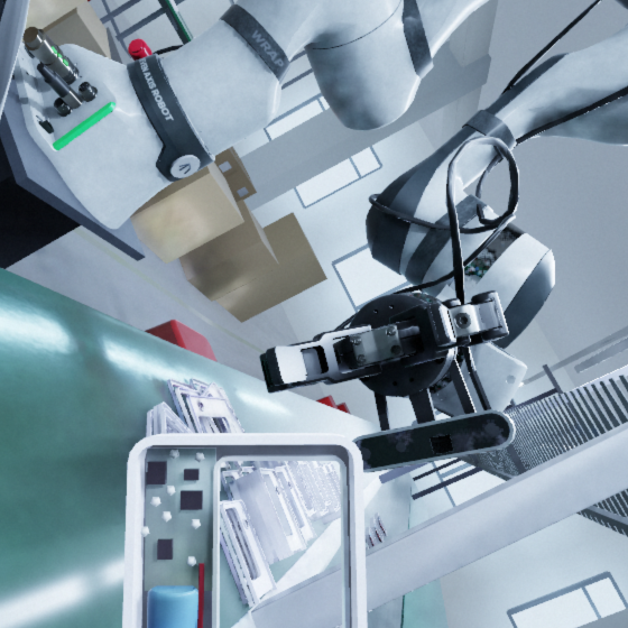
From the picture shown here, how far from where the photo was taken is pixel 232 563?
0.529m

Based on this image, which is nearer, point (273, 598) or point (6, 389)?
point (6, 389)

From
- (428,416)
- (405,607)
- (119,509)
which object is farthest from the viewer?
(405,607)

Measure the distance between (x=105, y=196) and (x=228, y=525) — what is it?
0.361m

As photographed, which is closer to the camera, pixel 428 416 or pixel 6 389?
pixel 6 389

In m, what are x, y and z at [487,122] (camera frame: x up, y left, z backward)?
(0.176, -0.159, -0.548)

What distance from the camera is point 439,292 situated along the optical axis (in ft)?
1.763

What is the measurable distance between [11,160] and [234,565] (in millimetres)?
428

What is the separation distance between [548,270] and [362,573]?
424 mm

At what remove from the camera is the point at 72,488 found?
0.355 metres

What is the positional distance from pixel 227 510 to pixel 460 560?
0.239 metres

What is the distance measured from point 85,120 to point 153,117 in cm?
6.6

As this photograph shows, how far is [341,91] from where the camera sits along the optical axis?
0.622m

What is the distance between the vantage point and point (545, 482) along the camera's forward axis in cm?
51.0

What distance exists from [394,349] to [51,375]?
0.245 m

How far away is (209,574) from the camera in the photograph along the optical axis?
0.148 metres

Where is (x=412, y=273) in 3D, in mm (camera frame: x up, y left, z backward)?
(38, -91, -545)

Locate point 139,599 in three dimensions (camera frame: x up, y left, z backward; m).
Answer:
(-0.077, 0.047, -0.145)

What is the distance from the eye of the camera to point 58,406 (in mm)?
386

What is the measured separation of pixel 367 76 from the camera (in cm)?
60.3

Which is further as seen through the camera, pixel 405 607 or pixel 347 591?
pixel 405 607

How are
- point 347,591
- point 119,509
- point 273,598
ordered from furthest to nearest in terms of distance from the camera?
1. point 273,598
2. point 119,509
3. point 347,591

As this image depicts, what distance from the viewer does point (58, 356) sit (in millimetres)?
419
